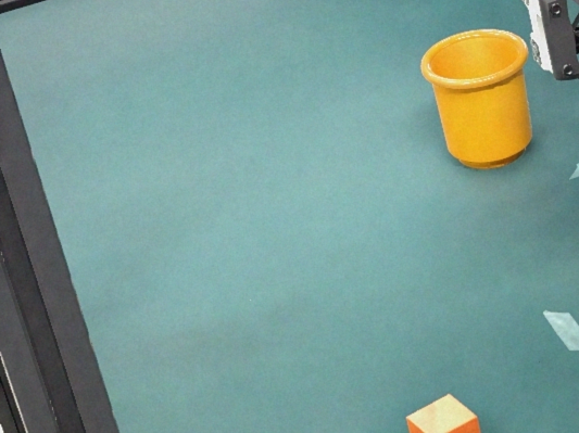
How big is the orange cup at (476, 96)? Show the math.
True size ~ 7.9 cm
Endpoints: (473, 30), (480, 169)
Size in pixels = sqrt((480 - 473)**2 + (169 - 30)**2) = 139 px
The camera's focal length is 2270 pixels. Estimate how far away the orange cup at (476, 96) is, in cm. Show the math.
Distance = focal length * true size / size in pixels = 2270 * 7.9 / 139 = 129.0 cm
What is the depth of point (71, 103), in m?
1.46
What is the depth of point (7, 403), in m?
1.17
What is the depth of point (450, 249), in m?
1.23
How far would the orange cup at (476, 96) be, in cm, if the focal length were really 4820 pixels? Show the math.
Distance = focal length * true size / size in pixels = 4820 * 7.9 / 139 = 273.9 cm
